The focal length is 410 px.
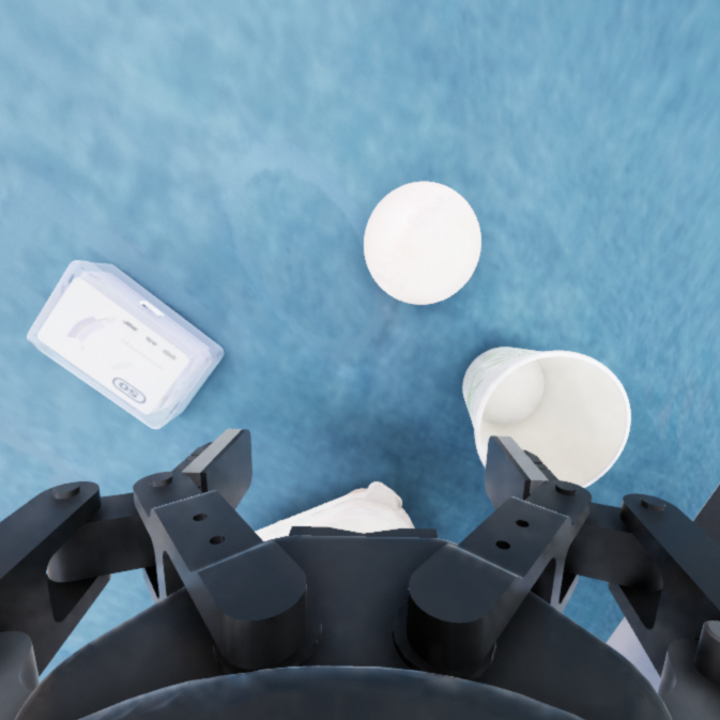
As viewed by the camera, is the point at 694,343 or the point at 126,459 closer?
the point at 694,343

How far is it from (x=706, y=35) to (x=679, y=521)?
284mm

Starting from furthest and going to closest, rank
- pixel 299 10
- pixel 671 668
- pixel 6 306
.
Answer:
1. pixel 6 306
2. pixel 299 10
3. pixel 671 668

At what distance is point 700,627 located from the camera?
62mm

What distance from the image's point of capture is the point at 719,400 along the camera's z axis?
0.839ft

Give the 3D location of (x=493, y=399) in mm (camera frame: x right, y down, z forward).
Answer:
(90, 28, 260)

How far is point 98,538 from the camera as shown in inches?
3.75

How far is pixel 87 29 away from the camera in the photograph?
0.243m

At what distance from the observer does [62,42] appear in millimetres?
245

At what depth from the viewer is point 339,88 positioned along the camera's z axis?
0.239 meters

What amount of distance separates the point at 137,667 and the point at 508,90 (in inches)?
11.30

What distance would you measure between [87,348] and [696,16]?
38.6cm

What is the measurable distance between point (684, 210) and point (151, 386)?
1.098 ft

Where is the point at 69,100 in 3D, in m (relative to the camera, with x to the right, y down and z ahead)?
(-0.159, -0.143, 0.250)

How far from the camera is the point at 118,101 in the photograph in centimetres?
24.8

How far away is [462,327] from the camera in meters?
0.258

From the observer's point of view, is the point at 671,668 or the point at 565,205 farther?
the point at 565,205

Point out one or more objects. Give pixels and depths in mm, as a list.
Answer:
- plastic box (103, 309): 238 mm
- light beige ball (438, 247): 192 mm
